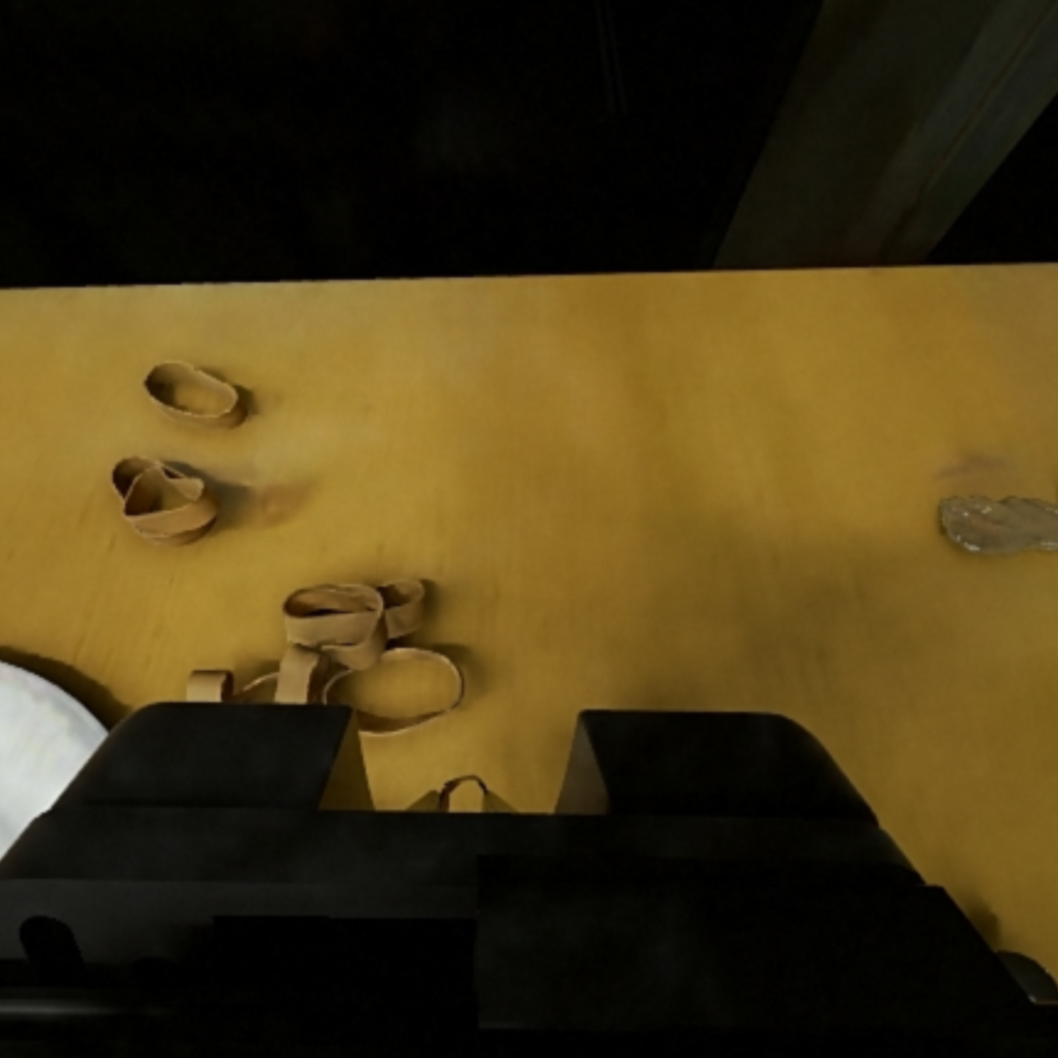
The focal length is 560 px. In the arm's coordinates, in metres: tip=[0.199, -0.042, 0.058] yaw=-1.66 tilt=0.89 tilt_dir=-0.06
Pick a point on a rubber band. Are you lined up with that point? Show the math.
Rubber band: at (352, 629)
Going straight down, the gripper lands at: (464, 807)
Error right in the picture ≈ -0.042 m
Error up in the picture ≈ 0.057 m
Picture right, in the arm's axes = (cos(yaw), sin(yaw)) = (cos(-1.66), sin(-1.66)) = (-0.089, -0.996)
Picture up, in the arm's axes = (-sin(yaw), cos(yaw)) = (0.996, -0.089)
Move = error right × picture right + error up × picture up = -0.042 × (-0.089, -0.996) + 0.057 × (0.996, -0.089) = (0.061, 0.037) m
New position = tip + move = (0.199, -0.042) + (0.061, 0.037) = (0.260, -0.005) m
Distance to move = √(0.061² + 0.037²) = 0.071 m
Lined up (within 0.02 m)? 0.071 ≥ 0.02, so no
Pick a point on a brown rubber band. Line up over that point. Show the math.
Brown rubber band: at (212, 423)
Going straight down, the gripper lands at: (464, 807)
Error right in the picture ≈ -0.122 m
Error up in the picture ≈ 0.161 m
Picture right, in the arm's axes = (cos(yaw), sin(yaw)) = (cos(-1.66), sin(-1.66)) = (-0.089, -0.996)
Picture up, in the arm's axes = (-sin(yaw), cos(yaw)) = (0.996, -0.089)
Move = error right × picture right + error up × picture up = -0.122 × (-0.089, -0.996) + 0.161 × (0.996, -0.089) = (0.171, 0.107) m
New position = tip + move = (0.199, -0.042) + (0.171, 0.107) = (0.370, 0.065) m
Distance to move = √(0.171² + 0.107²) = 0.202 m
Already lined up (within 0.02 m)? 0.202 ≥ 0.02, so no
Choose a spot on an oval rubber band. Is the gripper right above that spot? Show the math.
Oval rubber band: at (411, 654)
Going straight down, the gripper lands at: (464, 807)
Error right in the picture ≈ -0.021 m
Error up in the picture ≈ 0.050 m
Picture right, in the arm's axes = (cos(yaw), sin(yaw)) = (cos(-1.66), sin(-1.66)) = (-0.089, -0.996)
Picture up, in the arm's axes = (-sin(yaw), cos(yaw)) = (0.996, -0.089)
Move = error right × picture right + error up × picture up = -0.021 × (-0.089, -0.996) + 0.050 × (0.996, -0.089) = (0.052, 0.016) m
New position = tip + move = (0.199, -0.042) + (0.052, 0.016) = (0.251, -0.026) m
Distance to move = √(0.052² + 0.016²) = 0.054 m
Lined up (within 0.02 m)? 0.054 ≥ 0.02, so no
